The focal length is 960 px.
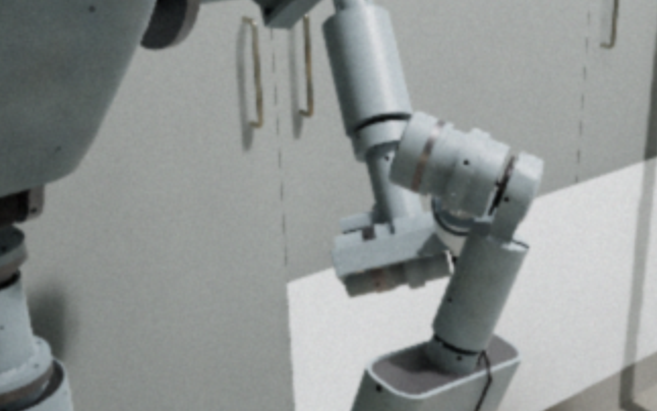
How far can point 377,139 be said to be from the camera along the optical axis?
981 millimetres

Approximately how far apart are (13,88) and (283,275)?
0.93m

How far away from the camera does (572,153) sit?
2.16m

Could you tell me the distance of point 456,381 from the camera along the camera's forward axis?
0.65m

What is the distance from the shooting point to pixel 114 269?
1.54 meters

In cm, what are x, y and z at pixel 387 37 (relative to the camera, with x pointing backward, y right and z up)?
(-101.5, 6.2, 17.3)

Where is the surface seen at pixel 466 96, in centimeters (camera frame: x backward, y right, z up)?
(-190.9, 27.4, 21.3)

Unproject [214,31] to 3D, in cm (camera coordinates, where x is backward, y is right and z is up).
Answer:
(-154.0, -17.6, 27.0)

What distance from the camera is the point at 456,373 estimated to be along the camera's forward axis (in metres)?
0.66

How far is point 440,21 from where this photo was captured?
1.81 metres

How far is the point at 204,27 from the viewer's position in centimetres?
152.7

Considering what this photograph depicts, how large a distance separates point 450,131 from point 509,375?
7.86 inches

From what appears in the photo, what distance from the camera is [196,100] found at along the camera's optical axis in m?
1.55

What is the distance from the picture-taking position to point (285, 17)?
1.15 m
